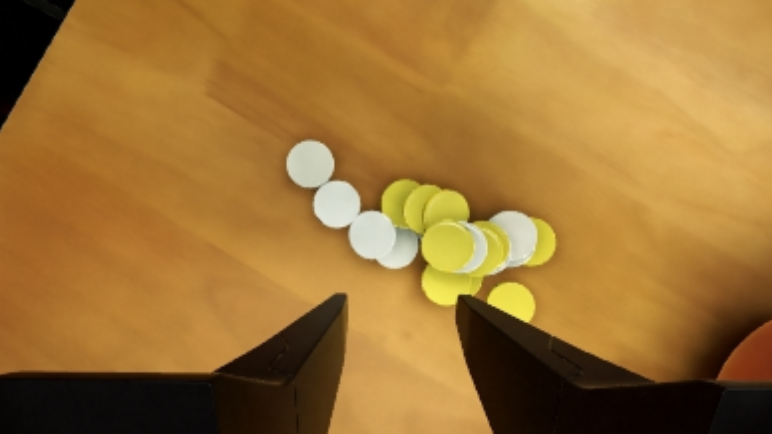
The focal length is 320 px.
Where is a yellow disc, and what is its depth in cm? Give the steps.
Location: (456, 253)
Endpoints: (424, 234), (471, 257)
Size in the image = √((471 - 424)² + (257 - 234)²) = 52 px
True size ≈ 2.8 cm
Depth = focal length · true size / size in the image = 320 · 2.8 / 52 = 17.2 cm
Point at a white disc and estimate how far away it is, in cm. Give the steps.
Location: (305, 162)
Endpoints: (286, 165), (333, 165)
Size in the image = 333 - 286 = 47 px
True size ≈ 2.8 cm
Depth = focal length · true size / size in the image = 320 · 2.8 / 47 = 19.1 cm
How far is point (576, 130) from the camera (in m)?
0.190
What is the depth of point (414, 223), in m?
0.180
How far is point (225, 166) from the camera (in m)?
0.196
